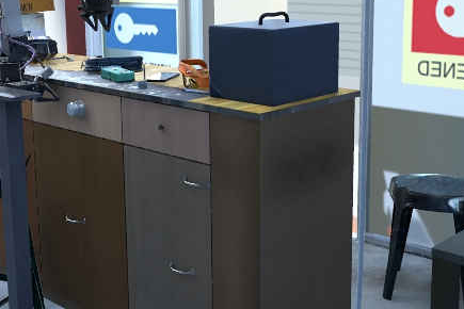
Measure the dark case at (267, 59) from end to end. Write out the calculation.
True size ≈ 39.1 cm
Endpoints: (209, 59), (338, 59)
Size in the image = 338 − 209 = 129 px
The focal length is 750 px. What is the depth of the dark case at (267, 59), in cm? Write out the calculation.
Depth = focal length × true size ÷ size in the image = 750 × 39.1 ÷ 129 = 227.3 cm
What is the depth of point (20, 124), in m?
2.318
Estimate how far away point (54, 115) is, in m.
2.705
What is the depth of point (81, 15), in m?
2.460
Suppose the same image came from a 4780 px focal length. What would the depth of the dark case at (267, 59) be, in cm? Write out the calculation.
Depth = focal length × true size ÷ size in the image = 4780 × 39.1 ÷ 129 = 1448.8 cm
